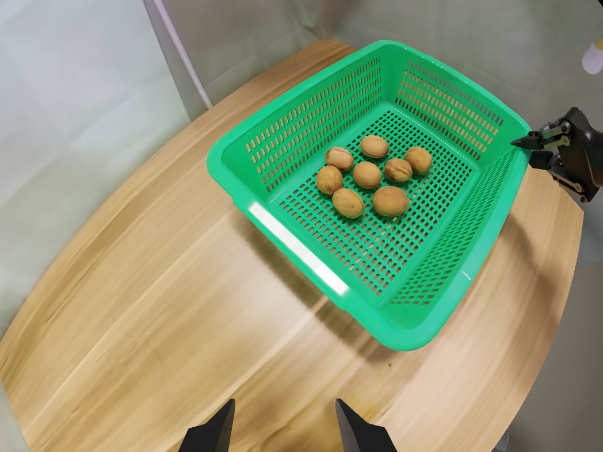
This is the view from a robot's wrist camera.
The depth of the spot at pixel (x=383, y=111) is 15.6 inches.
The green plastic basket near (x=489, y=203) has a depth from the camera of 9.1 inches.
The z-distance from the camera to the brown walnut near (x=346, y=202) is 11.8 inches.
Between the green plastic basket near (x=489, y=203) and the brown walnut near (x=346, y=202), the distance is 6.2 inches.
In this image, the depth of the spot at pixel (x=214, y=166) is roughly 9.3 inches.
The spot at pixel (x=217, y=436) lies at roughly 2.9 inches from the camera.
As far as I can tell, the spot at pixel (x=558, y=352) is 33.3 inches from the camera.
Comparing how far the spot at pixel (x=534, y=394) and the spot at pixel (x=503, y=449) are from the camera, the farther is the spot at pixel (x=534, y=394).
